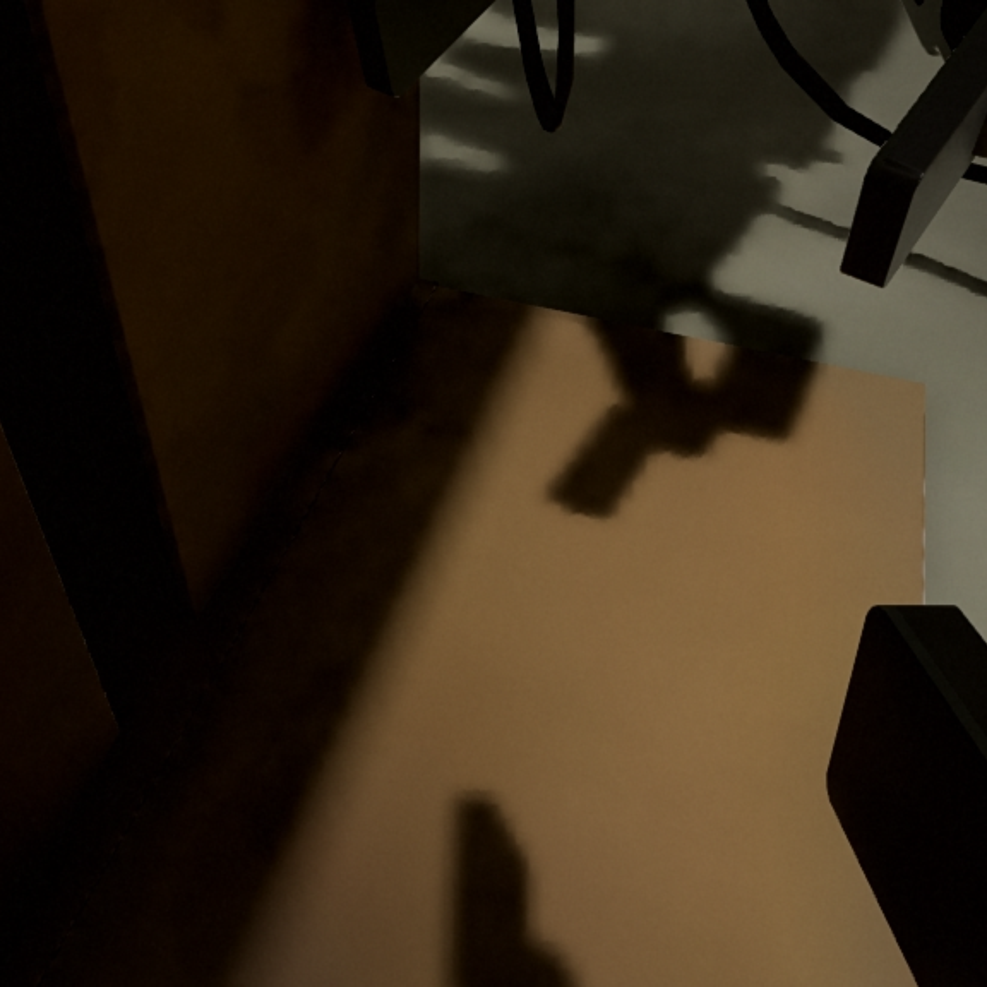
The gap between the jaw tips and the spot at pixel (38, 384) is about 192 mm.
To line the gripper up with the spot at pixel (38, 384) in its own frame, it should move 90 mm to the left and 50 mm down.
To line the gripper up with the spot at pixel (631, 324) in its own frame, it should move 67 mm to the right and 46 mm down.
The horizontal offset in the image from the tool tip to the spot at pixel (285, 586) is 21 mm to the left.
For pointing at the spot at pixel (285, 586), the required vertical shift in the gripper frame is down.
